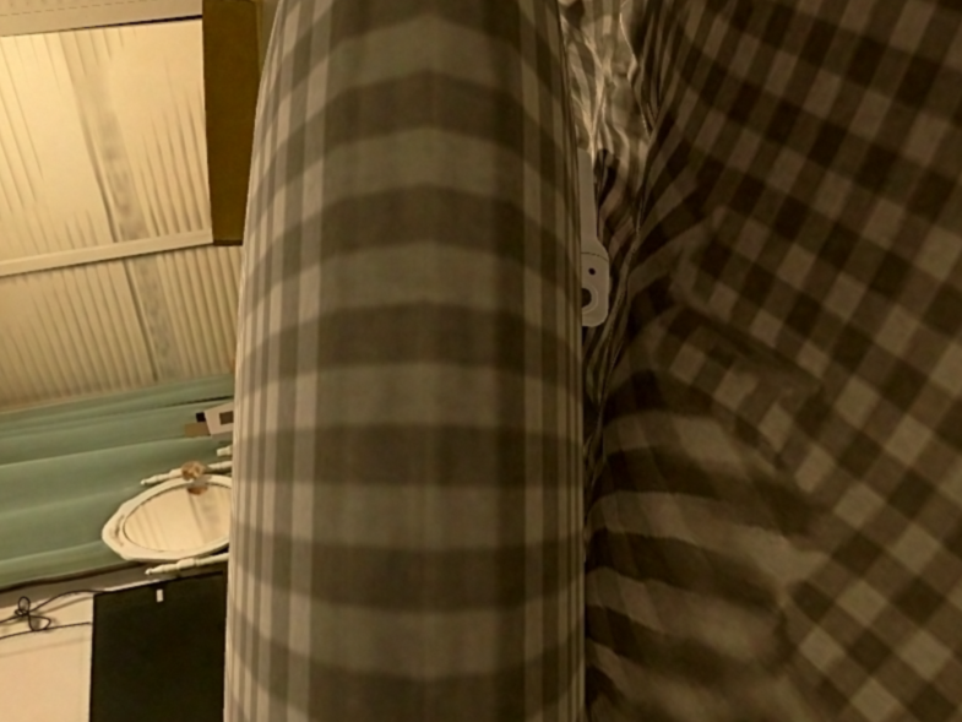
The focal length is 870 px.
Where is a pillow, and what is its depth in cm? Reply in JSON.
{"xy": [363, 327], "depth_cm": 15.8}
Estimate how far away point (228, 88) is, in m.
0.790
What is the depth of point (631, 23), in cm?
35.6
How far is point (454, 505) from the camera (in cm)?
15.1
